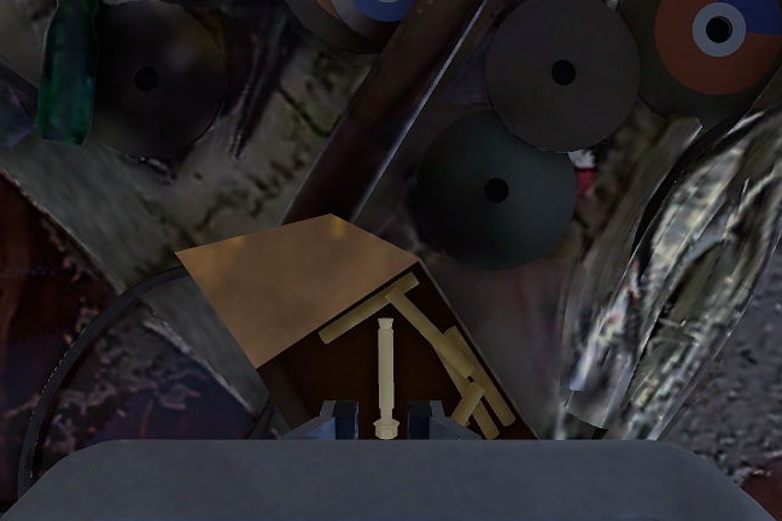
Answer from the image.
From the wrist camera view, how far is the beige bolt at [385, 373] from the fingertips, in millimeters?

Around 44 millimeters.

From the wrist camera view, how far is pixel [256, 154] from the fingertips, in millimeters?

Around 158 millimeters.

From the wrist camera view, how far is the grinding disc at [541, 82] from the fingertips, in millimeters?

Around 192 millimeters.

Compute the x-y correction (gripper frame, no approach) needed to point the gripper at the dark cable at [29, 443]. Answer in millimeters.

Left: 199 millimeters and down: 44 millimeters.

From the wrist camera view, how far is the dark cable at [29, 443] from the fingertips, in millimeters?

Around 211 millimeters.

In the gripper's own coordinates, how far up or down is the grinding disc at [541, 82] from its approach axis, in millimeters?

Up: 154 millimeters.

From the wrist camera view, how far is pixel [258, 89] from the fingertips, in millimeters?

Around 188 millimeters.

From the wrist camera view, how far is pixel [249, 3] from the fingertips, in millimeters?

Around 232 millimeters.

